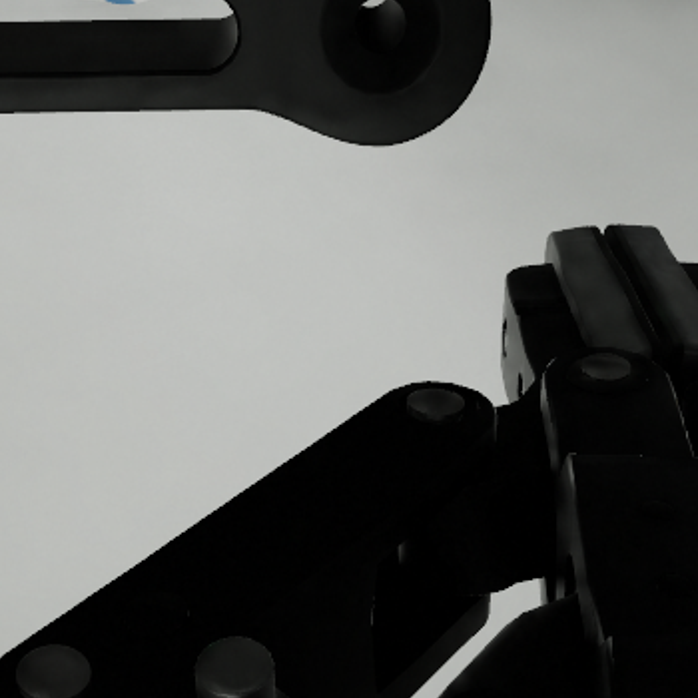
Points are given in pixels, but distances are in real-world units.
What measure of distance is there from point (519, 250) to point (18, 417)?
0.604 feet

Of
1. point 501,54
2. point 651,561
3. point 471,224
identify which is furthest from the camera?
point 471,224

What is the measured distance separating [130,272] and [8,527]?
0.12 meters

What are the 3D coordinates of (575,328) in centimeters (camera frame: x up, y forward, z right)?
(0.2, 14.3, 2.6)

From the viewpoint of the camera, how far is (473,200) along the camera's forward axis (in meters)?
0.40

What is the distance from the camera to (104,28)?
0.15 m

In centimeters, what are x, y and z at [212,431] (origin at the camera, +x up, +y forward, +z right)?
(-3.0, 43.7, -4.9)

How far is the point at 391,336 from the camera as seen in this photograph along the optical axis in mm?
421

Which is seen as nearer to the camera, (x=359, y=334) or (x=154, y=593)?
(x=154, y=593)

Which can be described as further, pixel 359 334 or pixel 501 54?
pixel 359 334

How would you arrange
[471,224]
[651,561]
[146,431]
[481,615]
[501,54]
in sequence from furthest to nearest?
[146,431]
[471,224]
[501,54]
[481,615]
[651,561]

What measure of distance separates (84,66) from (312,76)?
2.5 centimetres

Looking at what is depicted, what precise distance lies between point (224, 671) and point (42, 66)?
74 mm

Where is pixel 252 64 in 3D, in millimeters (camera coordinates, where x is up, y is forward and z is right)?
(30, 130, -10)

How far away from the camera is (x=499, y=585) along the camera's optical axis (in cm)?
12.4

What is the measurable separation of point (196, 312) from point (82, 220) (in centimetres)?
4.9

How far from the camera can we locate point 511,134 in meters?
0.39

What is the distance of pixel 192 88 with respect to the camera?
131 millimetres

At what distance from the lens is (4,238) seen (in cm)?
39.9

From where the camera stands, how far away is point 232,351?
42.2cm

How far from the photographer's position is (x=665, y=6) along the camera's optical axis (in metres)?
0.37

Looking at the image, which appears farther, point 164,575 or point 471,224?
point 471,224

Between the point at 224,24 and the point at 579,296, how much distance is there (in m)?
0.05
